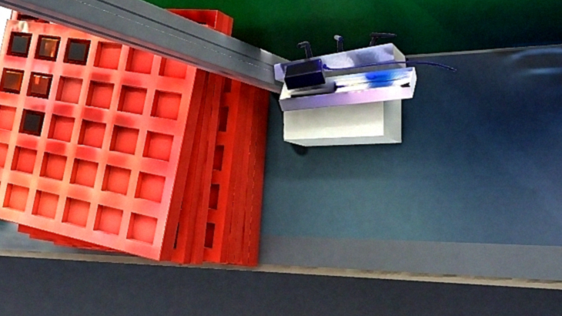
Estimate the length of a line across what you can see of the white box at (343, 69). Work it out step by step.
Actual span ≈ 25.6 cm
Opposite edges: (274, 77), (423, 61)
Span in the image = √((423 - 274)² + (77 - 61)²) = 150 px
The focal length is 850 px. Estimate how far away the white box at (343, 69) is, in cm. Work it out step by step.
Depth = focal length · actual span / span in the image = 850 · 25.6 / 150 = 145.1 cm
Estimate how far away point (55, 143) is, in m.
1.534
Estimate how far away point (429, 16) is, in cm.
151.2
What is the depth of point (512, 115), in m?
1.428
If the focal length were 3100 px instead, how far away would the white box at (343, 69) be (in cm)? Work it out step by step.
Depth = focal length · actual span / span in the image = 3100 · 25.6 / 150 = 529.1 cm
